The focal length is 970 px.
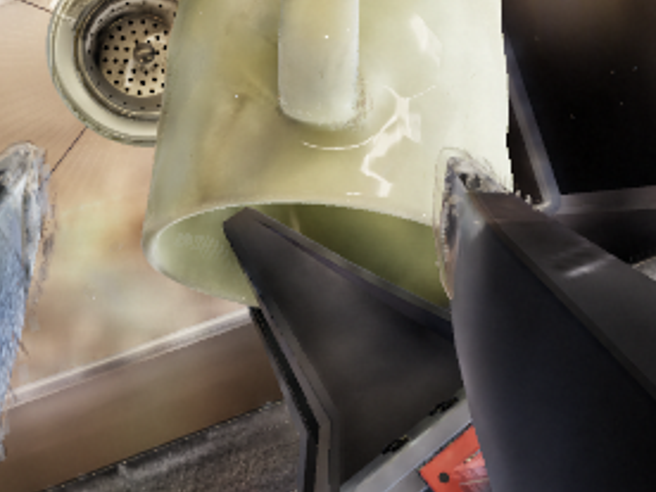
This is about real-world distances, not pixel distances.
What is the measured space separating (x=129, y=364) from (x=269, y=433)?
206 mm

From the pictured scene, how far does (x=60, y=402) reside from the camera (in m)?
0.493

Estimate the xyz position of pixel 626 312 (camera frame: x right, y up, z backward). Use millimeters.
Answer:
(24, -5, -83)

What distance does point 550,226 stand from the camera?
100 millimetres

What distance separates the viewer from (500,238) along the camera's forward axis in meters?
0.097

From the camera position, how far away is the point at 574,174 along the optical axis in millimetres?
607

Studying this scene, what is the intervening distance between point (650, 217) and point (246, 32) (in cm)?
34.8

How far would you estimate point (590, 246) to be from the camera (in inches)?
3.78

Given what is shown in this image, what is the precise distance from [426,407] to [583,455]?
0.565 feet

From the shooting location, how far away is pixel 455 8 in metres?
0.218

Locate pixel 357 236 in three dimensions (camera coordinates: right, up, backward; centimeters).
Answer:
(0.8, 0.3, -27.9)

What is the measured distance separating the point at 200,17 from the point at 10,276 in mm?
128

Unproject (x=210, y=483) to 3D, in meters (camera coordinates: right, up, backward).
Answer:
(-0.042, -0.082, -0.352)

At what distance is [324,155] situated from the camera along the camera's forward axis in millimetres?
196

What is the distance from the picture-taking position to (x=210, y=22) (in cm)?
21.8

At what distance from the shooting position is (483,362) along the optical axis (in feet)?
0.345
